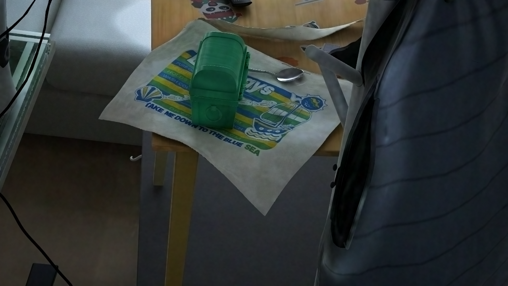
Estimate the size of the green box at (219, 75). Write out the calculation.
Actual size ≈ 15.6 cm
Endpoints: (208, 126), (229, 32)
Apparent size = √((229 - 208)² + (126 - 32)²) = 96 px
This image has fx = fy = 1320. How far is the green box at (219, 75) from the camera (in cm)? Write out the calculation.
Distance from the camera = focal length × actual size / apparent size = 1320 × 15.6 / 96 = 214.5 cm
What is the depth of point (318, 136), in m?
2.07
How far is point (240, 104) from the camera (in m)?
2.13
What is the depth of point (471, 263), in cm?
175.8
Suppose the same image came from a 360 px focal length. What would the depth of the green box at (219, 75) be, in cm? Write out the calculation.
Distance from the camera = focal length × actual size / apparent size = 360 × 15.6 / 96 = 58.5 cm
